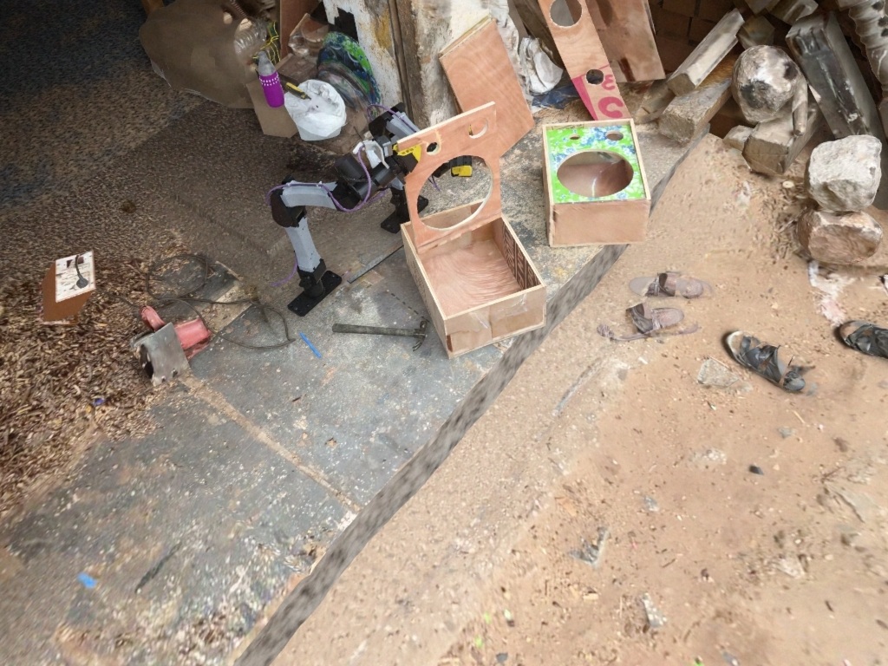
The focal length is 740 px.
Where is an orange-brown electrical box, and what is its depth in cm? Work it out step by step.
Position in the image: (69, 295)
Opposite edges: (67, 257), (70, 315)
Apparent span = sqrt((70 - 67)^2 + (315 - 257)^2) = 58 px
Actual span: about 19.4 cm
Depth = focal length * actual span / apparent span = 740 * 19.4 / 58 = 247.5 cm
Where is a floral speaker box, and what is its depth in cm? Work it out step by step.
Position in the image: (593, 211)
Opposite edges: (543, 187), (646, 179)
Apparent span = sqrt((646 - 543)^2 + (187 - 179)^2) = 103 px
Actual span: about 33.8 cm
Depth = focal length * actual span / apparent span = 740 * 33.8 / 103 = 242.8 cm
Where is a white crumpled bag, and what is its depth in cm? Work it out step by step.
Position in the image: (329, 107)
Opposite edges: (305, 81), (332, 136)
Apparent span = sqrt((332 - 305)^2 + (136 - 81)^2) = 61 px
Actual span: about 23.1 cm
Depth = focal length * actual span / apparent span = 740 * 23.1 / 61 = 280.2 cm
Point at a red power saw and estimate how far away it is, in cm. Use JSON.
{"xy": [170, 358], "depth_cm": 228.8}
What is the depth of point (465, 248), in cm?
253.8
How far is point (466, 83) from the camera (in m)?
2.664
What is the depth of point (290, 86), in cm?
285.3
